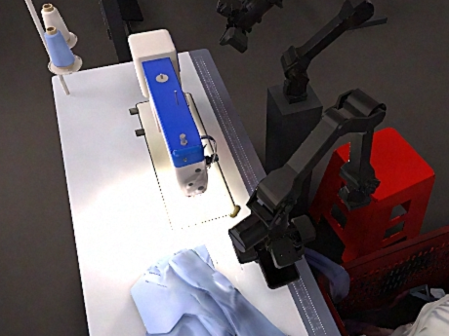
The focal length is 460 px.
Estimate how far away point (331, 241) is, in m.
2.047
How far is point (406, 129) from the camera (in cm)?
250.2
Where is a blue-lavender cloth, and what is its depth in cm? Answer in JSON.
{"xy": [341, 283], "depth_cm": 133.9}
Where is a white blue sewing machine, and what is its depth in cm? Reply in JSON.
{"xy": [191, 150], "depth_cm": 102.4}
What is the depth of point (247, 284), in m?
1.089
